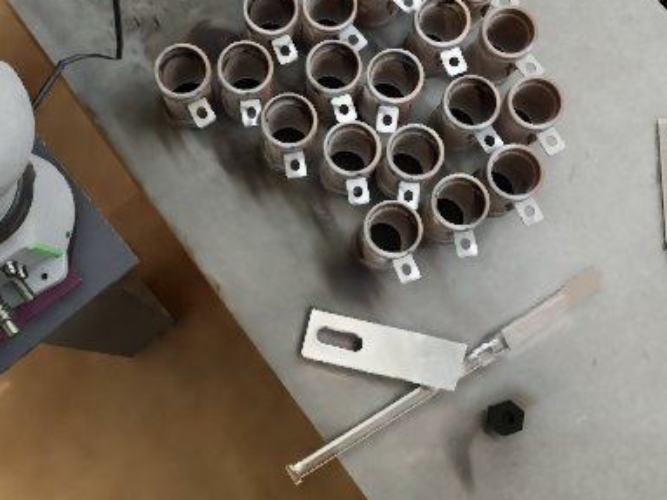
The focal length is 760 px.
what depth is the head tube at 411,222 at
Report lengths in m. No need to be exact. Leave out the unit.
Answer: 0.77
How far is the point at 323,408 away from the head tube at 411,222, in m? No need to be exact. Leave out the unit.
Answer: 0.22
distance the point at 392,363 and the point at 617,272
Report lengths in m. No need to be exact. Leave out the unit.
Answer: 0.26
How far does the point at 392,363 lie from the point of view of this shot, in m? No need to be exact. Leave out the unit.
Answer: 0.80
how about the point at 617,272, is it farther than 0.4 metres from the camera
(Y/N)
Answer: Y
